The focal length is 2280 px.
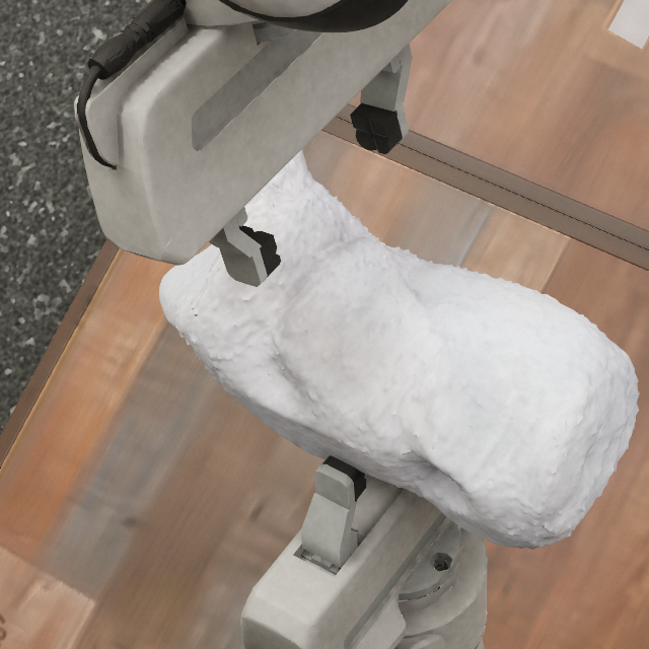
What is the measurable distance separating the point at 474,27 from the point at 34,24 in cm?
102.5

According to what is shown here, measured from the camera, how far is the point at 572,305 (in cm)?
137.8

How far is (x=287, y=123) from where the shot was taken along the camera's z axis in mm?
887

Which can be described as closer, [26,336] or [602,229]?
[602,229]

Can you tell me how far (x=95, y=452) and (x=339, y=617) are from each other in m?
0.452

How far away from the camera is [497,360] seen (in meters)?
0.931

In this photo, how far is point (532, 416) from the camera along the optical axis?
924 millimetres

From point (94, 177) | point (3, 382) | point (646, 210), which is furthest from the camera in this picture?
point (3, 382)

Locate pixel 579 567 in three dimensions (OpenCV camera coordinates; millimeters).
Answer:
(149, 142, 1329)

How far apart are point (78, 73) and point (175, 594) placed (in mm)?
1063

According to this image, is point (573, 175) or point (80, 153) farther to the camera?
point (80, 153)

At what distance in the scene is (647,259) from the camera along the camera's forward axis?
54.04 inches

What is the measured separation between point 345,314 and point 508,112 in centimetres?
51.2

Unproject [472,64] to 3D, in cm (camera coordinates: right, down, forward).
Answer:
(9.4, -16.5, 144.6)

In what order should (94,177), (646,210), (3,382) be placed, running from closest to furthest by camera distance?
(94,177)
(646,210)
(3,382)

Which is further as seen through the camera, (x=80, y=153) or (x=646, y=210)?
(x=80, y=153)

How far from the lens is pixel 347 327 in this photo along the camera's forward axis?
94.2cm

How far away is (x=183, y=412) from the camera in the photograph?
56.35 inches

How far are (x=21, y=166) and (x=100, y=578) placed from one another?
0.997m

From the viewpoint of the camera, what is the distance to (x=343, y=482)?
99.0 cm

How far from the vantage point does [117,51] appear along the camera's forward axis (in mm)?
819

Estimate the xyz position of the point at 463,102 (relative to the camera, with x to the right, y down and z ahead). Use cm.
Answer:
(8.8, -14.0, 143.9)

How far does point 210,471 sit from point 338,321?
485 millimetres
